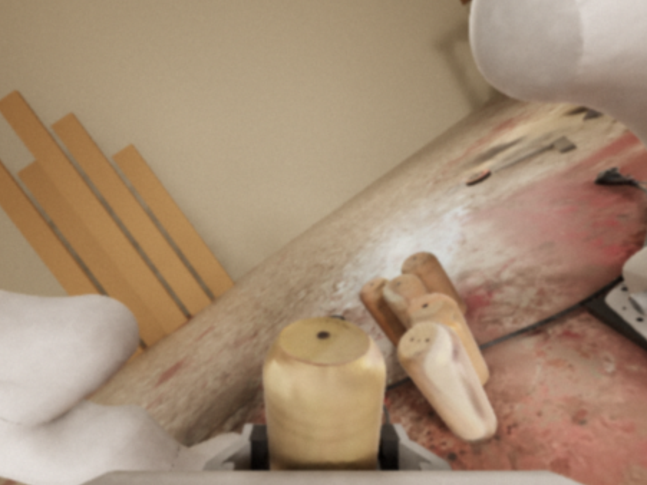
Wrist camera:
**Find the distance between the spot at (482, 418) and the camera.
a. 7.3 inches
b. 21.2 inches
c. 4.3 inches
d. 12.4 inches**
d. 12.4 inches

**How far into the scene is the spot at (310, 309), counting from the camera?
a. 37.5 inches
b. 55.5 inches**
a. 37.5 inches

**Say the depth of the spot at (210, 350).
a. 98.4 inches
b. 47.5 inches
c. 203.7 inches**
b. 47.5 inches

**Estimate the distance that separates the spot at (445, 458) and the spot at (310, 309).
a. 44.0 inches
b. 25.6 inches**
b. 25.6 inches

